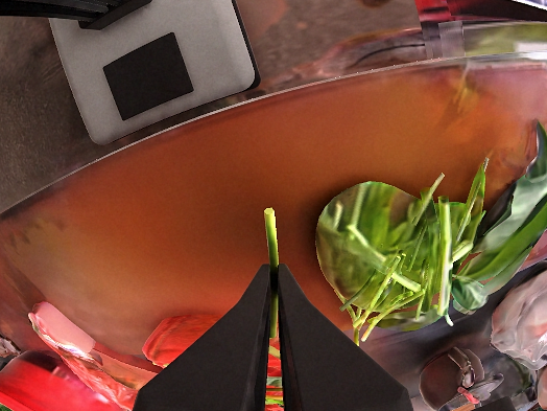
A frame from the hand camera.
whats closer to the camera the spot at pixel 105,40 or the teapot at pixel 445,371 -> the teapot at pixel 445,371
I need to know: is the spot at pixel 489,104 over 30 centimetres from the camera? -> no
Depth reading at the spot at pixel 184,202, in cm? Round it. -> 16 centimetres
Does the gap between the lens and the spot at pixel 253,72 exceed 38 centimetres? -> yes
Depth estimate for the spot at pixel 488,99, please. I need it in cm. Round it. -> 13 centimetres
Please give distance of the spot at pixel 184,202 from the teapot at pixel 445,371. I need it in cm. Round it. -> 31 centimetres
